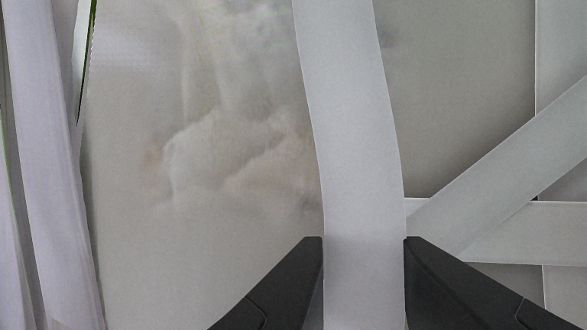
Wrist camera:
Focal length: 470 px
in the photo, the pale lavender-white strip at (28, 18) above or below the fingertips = above
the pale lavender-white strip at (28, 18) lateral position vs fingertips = left: 12 centimeters
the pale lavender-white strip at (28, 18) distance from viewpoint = 18 centimeters
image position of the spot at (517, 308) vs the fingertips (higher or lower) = lower
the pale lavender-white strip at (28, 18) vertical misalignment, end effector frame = up: 5 centimeters
